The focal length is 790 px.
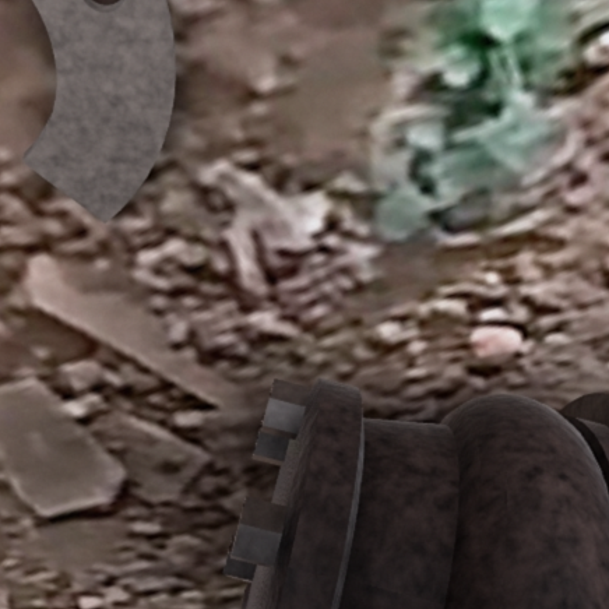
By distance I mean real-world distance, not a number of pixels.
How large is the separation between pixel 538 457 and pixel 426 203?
5.6 centimetres

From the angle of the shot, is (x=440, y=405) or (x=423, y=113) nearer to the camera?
(x=423, y=113)

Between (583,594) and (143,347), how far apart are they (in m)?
0.103

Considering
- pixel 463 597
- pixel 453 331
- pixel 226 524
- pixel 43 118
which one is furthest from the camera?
pixel 226 524

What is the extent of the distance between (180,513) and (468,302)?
0.092 m

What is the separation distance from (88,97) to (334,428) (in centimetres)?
7.2

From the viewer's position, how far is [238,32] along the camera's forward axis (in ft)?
0.449

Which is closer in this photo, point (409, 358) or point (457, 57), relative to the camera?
point (457, 57)

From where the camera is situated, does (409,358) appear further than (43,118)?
Yes

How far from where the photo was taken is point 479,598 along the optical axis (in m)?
0.123

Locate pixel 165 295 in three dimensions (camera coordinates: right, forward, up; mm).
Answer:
(-30, 171, 2)

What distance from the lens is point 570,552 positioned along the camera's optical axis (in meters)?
0.122

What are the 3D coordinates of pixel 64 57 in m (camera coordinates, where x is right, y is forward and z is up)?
(-0.040, 0.132, 0.042)

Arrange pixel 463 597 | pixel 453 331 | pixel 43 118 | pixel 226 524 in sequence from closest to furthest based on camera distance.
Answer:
pixel 463 597 < pixel 43 118 < pixel 453 331 < pixel 226 524

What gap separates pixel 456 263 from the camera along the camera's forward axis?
0.561ft

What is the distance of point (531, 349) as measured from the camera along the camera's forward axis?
0.614 feet

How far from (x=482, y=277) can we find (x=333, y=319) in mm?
34

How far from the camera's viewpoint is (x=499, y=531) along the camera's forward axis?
4.97 inches

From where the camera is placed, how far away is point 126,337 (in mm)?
175

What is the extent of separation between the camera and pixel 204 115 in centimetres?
14.9

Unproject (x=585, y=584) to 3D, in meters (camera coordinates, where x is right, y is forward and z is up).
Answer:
(0.043, 0.121, -0.042)

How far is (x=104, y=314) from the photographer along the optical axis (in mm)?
172
